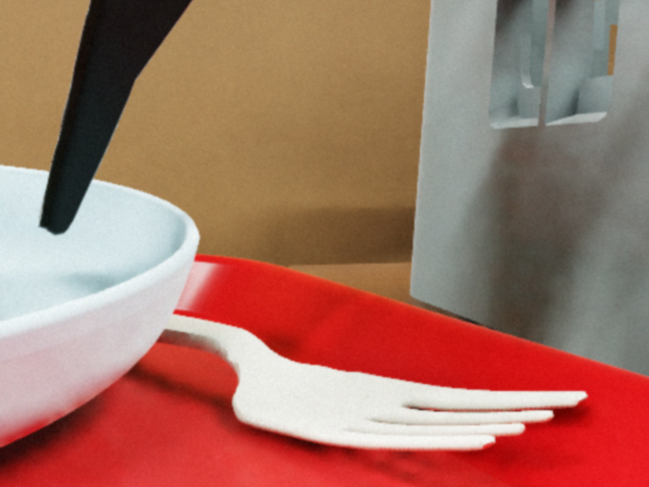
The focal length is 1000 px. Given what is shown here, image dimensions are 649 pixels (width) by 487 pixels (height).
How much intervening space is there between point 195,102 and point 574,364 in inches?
11.18

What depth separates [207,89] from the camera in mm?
400

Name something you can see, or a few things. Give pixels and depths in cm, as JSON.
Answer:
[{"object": "white fork", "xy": [306, 391], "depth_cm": 16.5}]

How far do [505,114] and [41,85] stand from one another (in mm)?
191

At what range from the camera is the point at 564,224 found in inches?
9.10

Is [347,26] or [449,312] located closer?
[449,312]

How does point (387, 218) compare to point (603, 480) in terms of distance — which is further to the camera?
point (387, 218)

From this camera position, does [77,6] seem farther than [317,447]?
Yes

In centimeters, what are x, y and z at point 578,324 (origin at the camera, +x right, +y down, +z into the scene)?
(5.7, 1.8, 22.3)

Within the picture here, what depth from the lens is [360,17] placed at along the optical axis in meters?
0.41

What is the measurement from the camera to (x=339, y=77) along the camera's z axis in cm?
41.4

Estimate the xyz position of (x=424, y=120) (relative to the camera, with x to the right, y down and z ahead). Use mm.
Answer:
(32, -40, 320)

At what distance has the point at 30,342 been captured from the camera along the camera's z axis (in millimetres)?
119

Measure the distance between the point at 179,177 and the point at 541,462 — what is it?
0.942ft

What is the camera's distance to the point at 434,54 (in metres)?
0.31

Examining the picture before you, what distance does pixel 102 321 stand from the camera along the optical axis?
13.1cm

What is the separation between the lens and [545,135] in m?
0.24

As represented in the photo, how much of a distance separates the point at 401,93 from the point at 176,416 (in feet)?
0.91
